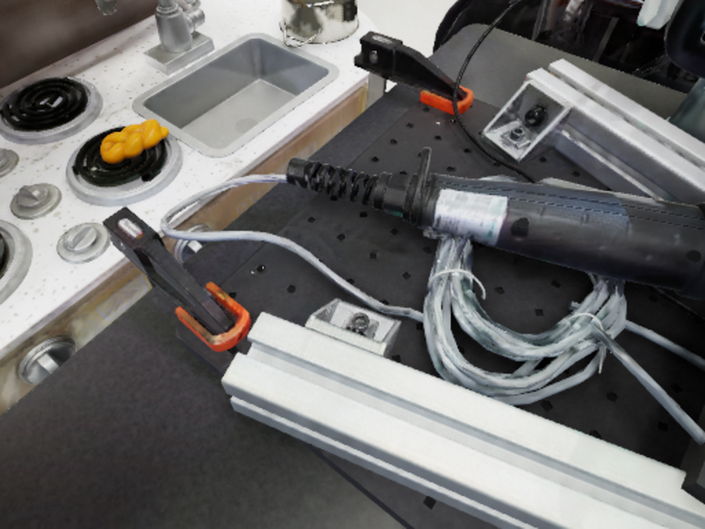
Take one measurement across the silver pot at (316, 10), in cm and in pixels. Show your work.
Physical size ≈ 11.8 cm
Edges: (280, 13), (356, 13)
Size in pixels = 356 − 280 = 76 px
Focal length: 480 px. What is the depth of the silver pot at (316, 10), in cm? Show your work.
Distance from the camera = focal length × physical size ÷ size in pixels = 480 × 11.8 ÷ 76 = 74.5 cm
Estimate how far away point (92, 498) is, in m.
0.233
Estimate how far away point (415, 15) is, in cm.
192.2
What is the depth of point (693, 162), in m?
0.310
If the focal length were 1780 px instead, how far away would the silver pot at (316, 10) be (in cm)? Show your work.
Distance from the camera = focal length × physical size ÷ size in pixels = 1780 × 11.8 ÷ 76 = 276.4 cm
